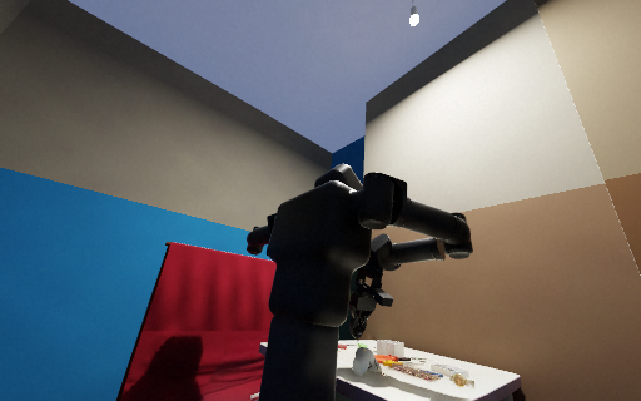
Input: Estimate the camera's range to the clear bead box located at (427,376). Report lengths in m.
Output: 0.77m
Input: Camera distance of point (249,282)? Report lengths in m.
Output: 1.48m
Input: Ranking point (184,336) and the white cushion located at (362,360) by distance from the camera, which comes out farther?
Output: Point (184,336)
